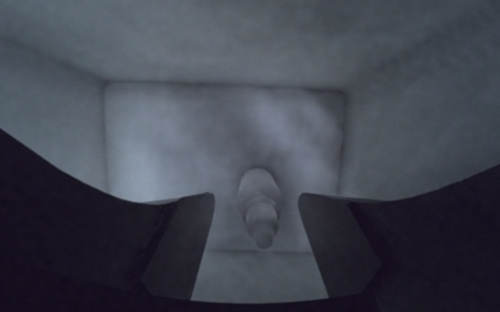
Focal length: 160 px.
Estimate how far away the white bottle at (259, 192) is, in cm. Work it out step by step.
Physical size ~ 2.6 cm
Opposite edges: (237, 195), (278, 190)
Size in pixels = sqrt((278 - 237)**2 + (195 - 190)**2) = 41 px
Distance = focal length * physical size / size in pixels = 160 * 2.6 / 41 = 10.1 cm
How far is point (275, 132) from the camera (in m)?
0.14
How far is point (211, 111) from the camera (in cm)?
14.3
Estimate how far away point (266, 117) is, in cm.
14.4
